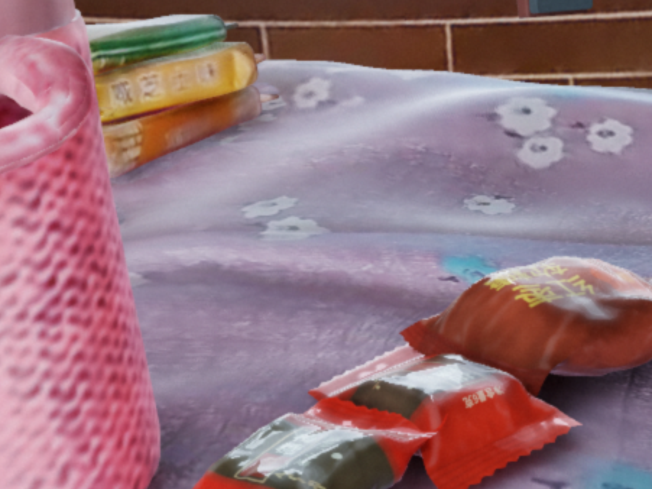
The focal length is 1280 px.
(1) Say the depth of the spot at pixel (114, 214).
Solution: 26.3 centimetres.
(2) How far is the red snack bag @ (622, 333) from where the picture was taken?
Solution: 31.0 centimetres.
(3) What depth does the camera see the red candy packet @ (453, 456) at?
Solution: 27.7 centimetres.
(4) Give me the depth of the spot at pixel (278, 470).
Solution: 25.7 centimetres.
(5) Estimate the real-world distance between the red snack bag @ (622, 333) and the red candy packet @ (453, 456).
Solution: 6.1 centimetres.
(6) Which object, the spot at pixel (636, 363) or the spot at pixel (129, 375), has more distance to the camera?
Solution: The spot at pixel (636, 363).
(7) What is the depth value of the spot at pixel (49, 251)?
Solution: 23.9 centimetres.
